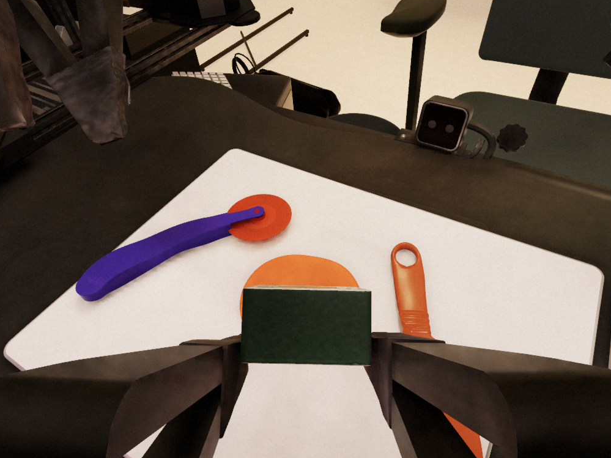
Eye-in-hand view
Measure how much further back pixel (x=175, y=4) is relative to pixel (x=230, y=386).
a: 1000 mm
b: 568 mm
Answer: b
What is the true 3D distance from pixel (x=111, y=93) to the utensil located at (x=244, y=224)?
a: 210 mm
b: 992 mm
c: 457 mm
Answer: a
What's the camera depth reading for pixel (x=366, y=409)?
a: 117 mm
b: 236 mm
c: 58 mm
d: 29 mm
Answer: b
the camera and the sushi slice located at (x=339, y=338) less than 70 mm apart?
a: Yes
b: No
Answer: b
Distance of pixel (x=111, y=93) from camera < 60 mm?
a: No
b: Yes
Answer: a
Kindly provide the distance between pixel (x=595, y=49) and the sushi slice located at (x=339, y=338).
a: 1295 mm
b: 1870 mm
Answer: a
